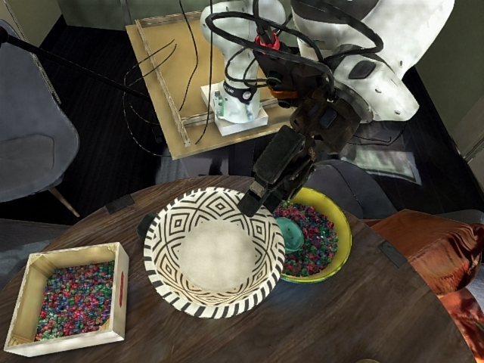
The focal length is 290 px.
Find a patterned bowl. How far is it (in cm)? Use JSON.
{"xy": [226, 246], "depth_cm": 35.2}
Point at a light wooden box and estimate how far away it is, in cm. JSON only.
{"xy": [27, 302], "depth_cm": 42.2}
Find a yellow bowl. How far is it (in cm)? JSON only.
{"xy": [343, 247], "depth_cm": 47.8}
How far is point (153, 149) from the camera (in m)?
2.040
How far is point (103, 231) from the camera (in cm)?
54.3
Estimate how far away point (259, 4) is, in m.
0.785
